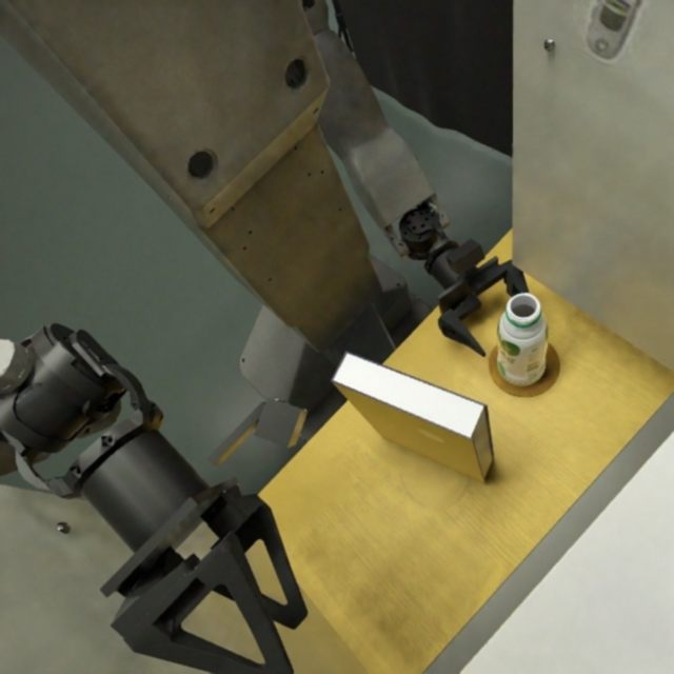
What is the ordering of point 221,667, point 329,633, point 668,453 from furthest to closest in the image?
point 329,633 → point 668,453 → point 221,667

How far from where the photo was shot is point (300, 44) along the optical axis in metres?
0.449

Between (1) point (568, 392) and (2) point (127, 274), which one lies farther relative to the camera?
(2) point (127, 274)

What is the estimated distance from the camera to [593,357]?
29.50 inches

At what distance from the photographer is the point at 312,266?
74.4cm

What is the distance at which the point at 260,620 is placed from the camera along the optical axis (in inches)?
10.22

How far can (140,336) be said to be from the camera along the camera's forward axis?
201.5 cm

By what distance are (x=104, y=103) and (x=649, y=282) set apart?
0.499m

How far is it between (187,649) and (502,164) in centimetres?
188.7

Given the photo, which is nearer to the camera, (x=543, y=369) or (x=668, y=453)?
(x=668, y=453)

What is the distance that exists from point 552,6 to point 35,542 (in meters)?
0.481

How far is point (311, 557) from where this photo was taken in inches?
29.58

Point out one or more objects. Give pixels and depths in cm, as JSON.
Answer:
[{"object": "book", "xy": [427, 413], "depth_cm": 51.4}, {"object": "white plastic bottle", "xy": [521, 333], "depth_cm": 61.7}]

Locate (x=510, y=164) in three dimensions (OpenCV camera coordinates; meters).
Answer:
(0.614, -0.611, 1.836)

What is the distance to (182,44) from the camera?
0.382 metres

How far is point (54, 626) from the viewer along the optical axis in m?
0.264

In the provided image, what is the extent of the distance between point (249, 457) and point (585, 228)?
1.368 meters

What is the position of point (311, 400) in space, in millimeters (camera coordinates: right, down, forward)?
(-67, 167, 1353)
